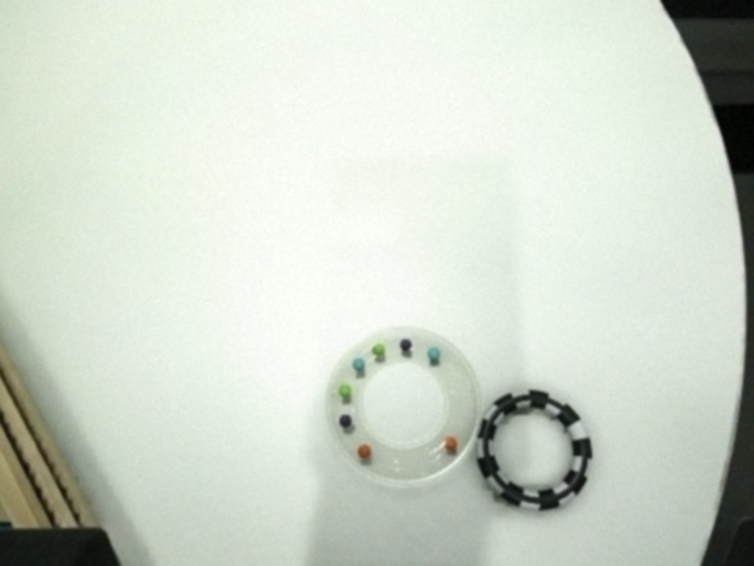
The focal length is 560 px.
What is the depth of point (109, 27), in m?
0.400
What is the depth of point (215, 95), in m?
0.379
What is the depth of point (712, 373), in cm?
31.3
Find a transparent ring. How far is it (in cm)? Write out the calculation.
Pixel: (421, 352)
Endpoints: (346, 349), (460, 462)
Size in the image = √((460 - 346)² + (462 - 349)²) = 161 px
True size ≈ 8.1 cm
Distance from the camera = focal length × true size / size in the image = 560 × 8.1 / 161 = 28.2 cm
